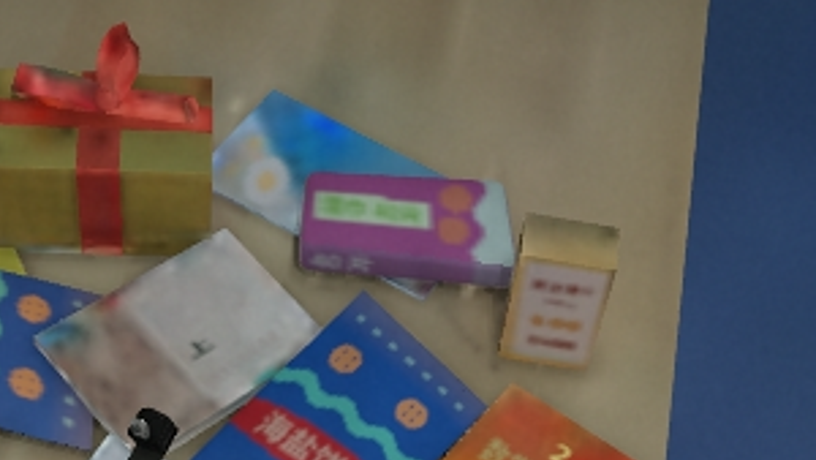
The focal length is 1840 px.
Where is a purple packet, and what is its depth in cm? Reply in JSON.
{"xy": [428, 221], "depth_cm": 180.2}
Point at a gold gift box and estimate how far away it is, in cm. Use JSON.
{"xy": [53, 156], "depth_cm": 167.5}
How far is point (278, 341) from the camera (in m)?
1.722
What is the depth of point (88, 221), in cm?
173.1
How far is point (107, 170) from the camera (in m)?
1.678
